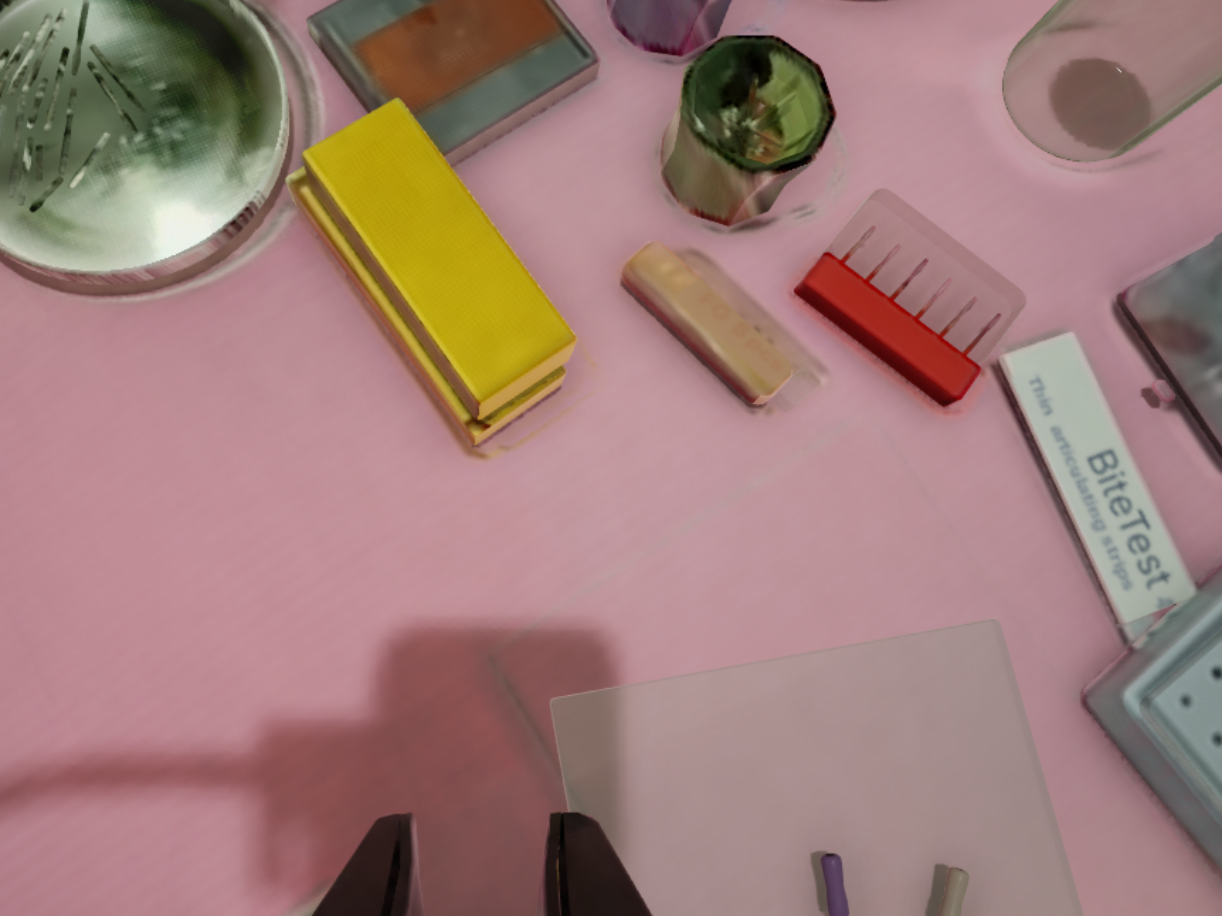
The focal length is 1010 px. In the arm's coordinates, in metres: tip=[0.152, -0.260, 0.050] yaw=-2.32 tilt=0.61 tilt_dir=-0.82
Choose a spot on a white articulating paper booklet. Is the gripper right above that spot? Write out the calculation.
White articulating paper booklet: at (1110, 505)
Where the gripper would land: (458, 759)
Offset right in the image ≈ 0.135 m
Offset up in the image ≈ 0.047 m
Image right, in the arm's axes = (cos(yaw), sin(yaw)) = (cos(-2.32), sin(-2.32)) = (-0.681, -0.732)
Image up, in the arm's axes = (-sin(yaw), cos(yaw)) = (0.732, -0.681)
Move = offset right * image right + offset up * image up = 0.135 * (-0.681, -0.732) + 0.047 * (0.732, -0.681) = (-0.058, -0.131) m
Goal = tip + move = (0.152, -0.260) + (-0.058, -0.131) = (0.094, -0.391) m
Length of the move = sqrt((-0.058)^2 + (-0.131)^2) = 0.143 m
Lined up (within 0.02 m)? 0.143 >= 0.02, so no
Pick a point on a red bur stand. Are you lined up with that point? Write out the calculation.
Red bur stand: at (910, 314)
Where the gripper would land: (458, 759)
Offset right in the image ≈ 0.094 m
Offset up in the image ≈ 0.086 m
Image right, in the arm's axes = (cos(yaw), sin(yaw)) = (cos(-2.32), sin(-2.32)) = (-0.681, -0.732)
Image up, in the arm's axes = (-sin(yaw), cos(yaw)) = (0.732, -0.681)
Move = offset right * image right + offset up * image up = 0.094 * (-0.681, -0.732) + 0.086 * (0.732, -0.681) = (-0.001, -0.127) m
Goal = tip + move = (0.152, -0.260) + (-0.001, -0.127) = (0.151, -0.387) m
Length of the move = sqrt((-0.001)^2 + (-0.127)^2) = 0.127 m
Lined up (within 0.02 m)? 0.127 >= 0.02, so no
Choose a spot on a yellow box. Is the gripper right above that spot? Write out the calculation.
Yellow box: at (478, 292)
Where the gripper would land: (458, 759)
Offset right in the image ≈ 0.003 m
Offset up in the image ≈ 0.083 m
Image right, in the arm's axes = (cos(yaw), sin(yaw)) = (cos(-2.32), sin(-2.32)) = (-0.681, -0.732)
Image up, in the arm's axes = (-sin(yaw), cos(yaw)) = (0.732, -0.681)
Move = offset right * image right + offset up * image up = 0.003 * (-0.681, -0.732) + 0.083 * (0.732, -0.681) = (0.059, -0.059) m
Goal = tip + move = (0.152, -0.260) + (0.059, -0.059) = (0.211, -0.319) m
Length of the move = sqrt(0.059^2 + (-0.059)^2) = 0.083 m
Lined up (within 0.02 m)? 0.083 >= 0.02, so no
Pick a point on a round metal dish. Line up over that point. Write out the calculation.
Round metal dish: at (183, 78)
Where the gripper would land: (458, 759)
Offset right in the image ≈ -0.060 m
Offset up in the image ≈ 0.139 m
Image right, in the arm's axes = (cos(yaw), sin(yaw)) = (cos(-2.32), sin(-2.32)) = (-0.681, -0.732)
Image up, in the arm's axes = (-sin(yaw), cos(yaw)) = (0.732, -0.681)
Move = offset right * image right + offset up * image up = -0.060 * (-0.681, -0.732) + 0.139 * (0.732, -0.681) = (0.143, -0.051) m
Goal = tip + move = (0.152, -0.260) + (0.143, -0.051) = (0.295, -0.311) m
Length of the move = sqrt(0.143^2 + (-0.051)^2) = 0.152 m
Lined up before moving (within 0.02 m)? 0.152 >= 0.02, so no
